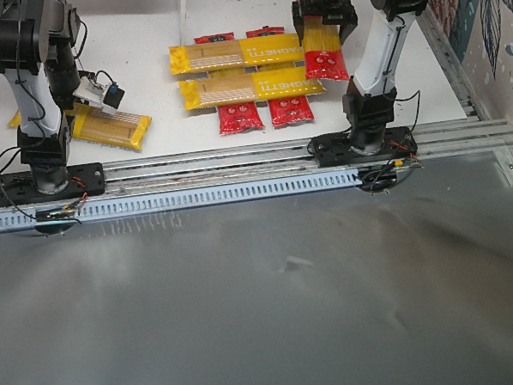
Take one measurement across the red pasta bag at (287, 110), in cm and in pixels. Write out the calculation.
Actual span ≈ 8.4 cm
Opposite edges: (270, 113), (310, 106)
Apparent span = √((310 - 270)² + (113 - 106)²) = 41 px
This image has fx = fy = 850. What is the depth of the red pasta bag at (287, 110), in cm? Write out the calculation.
Distance from the camera = focal length · actual span / apparent span = 850 · 8.4 / 41 = 174.1 cm
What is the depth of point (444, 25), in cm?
197.4
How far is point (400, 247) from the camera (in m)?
1.539
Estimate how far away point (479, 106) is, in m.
1.843
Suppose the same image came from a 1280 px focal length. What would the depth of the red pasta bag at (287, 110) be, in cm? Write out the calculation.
Distance from the camera = focal length · actual span / apparent span = 1280 · 8.4 / 41 = 262.2 cm
